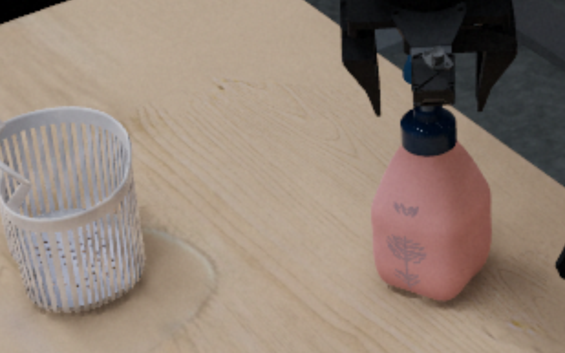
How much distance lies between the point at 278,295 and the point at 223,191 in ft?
0.457

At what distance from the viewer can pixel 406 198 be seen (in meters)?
1.390

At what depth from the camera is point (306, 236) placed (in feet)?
4.933

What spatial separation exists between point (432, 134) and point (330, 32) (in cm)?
39.0

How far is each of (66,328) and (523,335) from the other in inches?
12.44

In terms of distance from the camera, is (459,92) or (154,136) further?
(459,92)

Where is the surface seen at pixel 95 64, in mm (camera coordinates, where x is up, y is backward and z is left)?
(94, -1726, 156)

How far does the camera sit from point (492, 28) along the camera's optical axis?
130.5cm

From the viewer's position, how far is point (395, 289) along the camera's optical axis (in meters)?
1.444

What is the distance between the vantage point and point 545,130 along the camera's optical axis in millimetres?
2698

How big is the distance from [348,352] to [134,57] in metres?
0.439

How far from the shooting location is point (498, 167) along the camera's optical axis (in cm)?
156.0

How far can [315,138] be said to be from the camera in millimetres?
1611

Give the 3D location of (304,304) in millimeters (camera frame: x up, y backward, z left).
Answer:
(-89, -1437, -15)

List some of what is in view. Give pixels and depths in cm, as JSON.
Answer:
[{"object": "pink pump bottle", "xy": [410, 213], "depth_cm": 139.1}, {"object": "white basket", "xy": [123, 253], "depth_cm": 143.6}]

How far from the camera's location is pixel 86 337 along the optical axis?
1.423 meters
